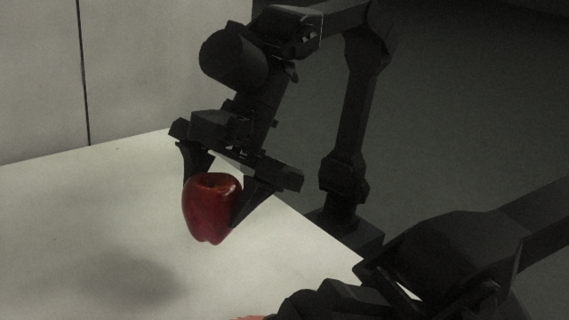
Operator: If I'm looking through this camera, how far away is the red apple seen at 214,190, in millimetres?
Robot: The z-distance from the camera to the red apple seen at 214,190 is 611 mm.
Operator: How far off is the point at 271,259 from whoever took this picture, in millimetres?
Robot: The depth at the point at 271,259 is 745 mm.
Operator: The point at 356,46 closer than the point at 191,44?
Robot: Yes
